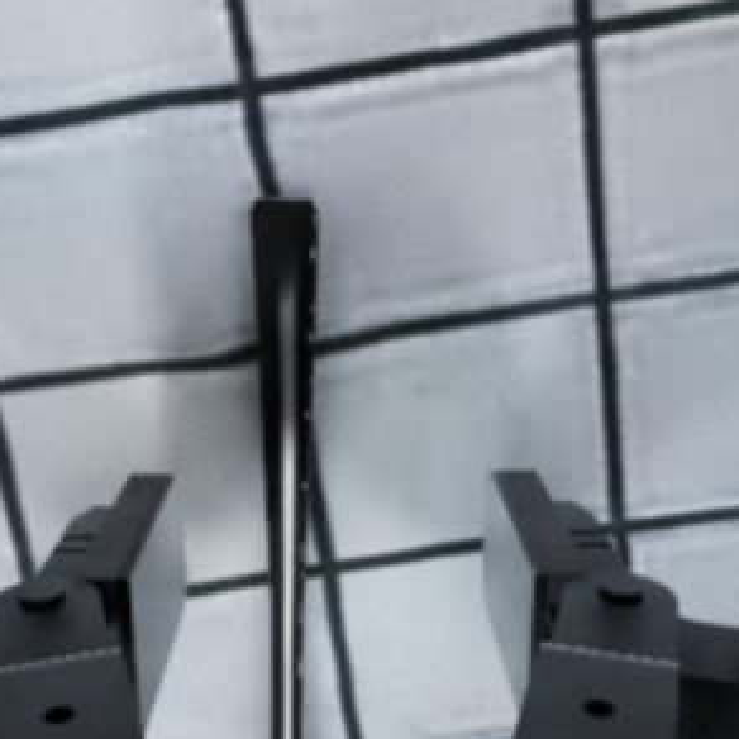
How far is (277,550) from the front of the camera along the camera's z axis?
0.546 feet

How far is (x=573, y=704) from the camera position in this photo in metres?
0.085

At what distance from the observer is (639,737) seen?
0.265ft

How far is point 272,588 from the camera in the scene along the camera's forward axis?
168mm

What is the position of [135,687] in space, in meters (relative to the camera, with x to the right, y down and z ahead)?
(-0.028, 0.038, 0.123)

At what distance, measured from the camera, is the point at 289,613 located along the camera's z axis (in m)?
0.169

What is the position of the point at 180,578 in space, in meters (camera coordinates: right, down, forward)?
(-0.028, 0.032, 0.155)

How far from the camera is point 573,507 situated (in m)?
0.150

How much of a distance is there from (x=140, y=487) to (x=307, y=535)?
0.031 meters

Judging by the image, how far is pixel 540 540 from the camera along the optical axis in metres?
0.130

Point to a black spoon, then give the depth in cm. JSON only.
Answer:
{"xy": [284, 421], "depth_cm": 16.1}

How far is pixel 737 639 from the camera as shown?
11.5cm
